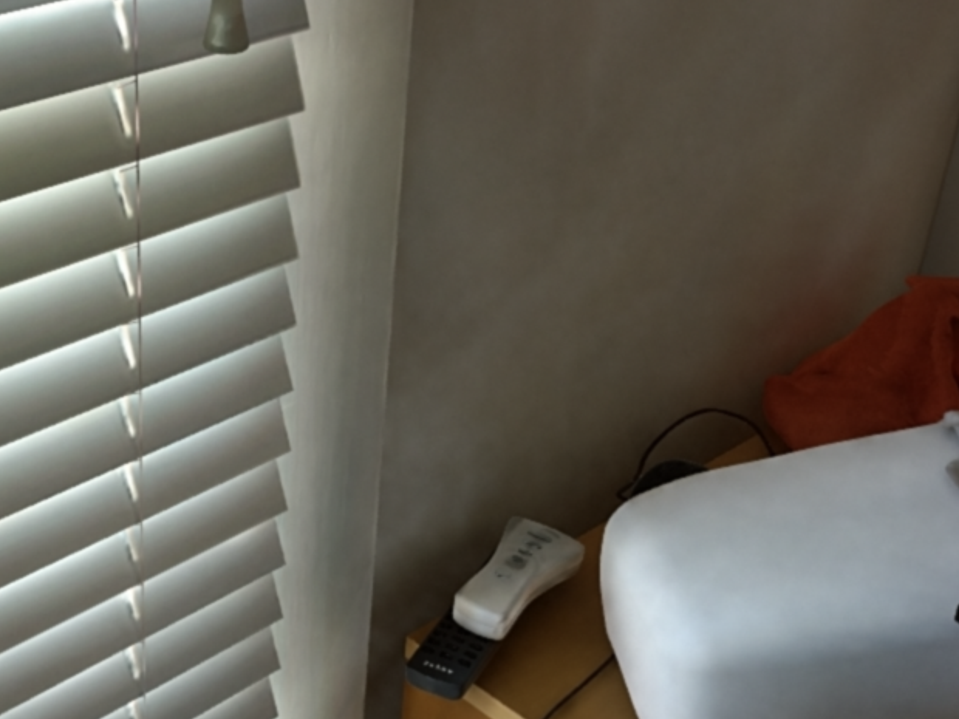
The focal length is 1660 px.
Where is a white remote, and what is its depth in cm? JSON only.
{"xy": [508, 582], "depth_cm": 127.6}
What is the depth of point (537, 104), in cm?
118.7
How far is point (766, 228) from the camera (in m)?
1.539
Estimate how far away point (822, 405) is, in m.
1.575
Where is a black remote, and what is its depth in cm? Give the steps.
Position in the image: (460, 654)
Opposite edges: (438, 621), (490, 659)
Size in the image = sqrt((490 - 438)^2 + (659 - 621)^2) = 64 px
Real size: about 4.9 cm
Depth = focal length * real size / size in the image = 1660 * 4.9 / 64 = 127.1 cm
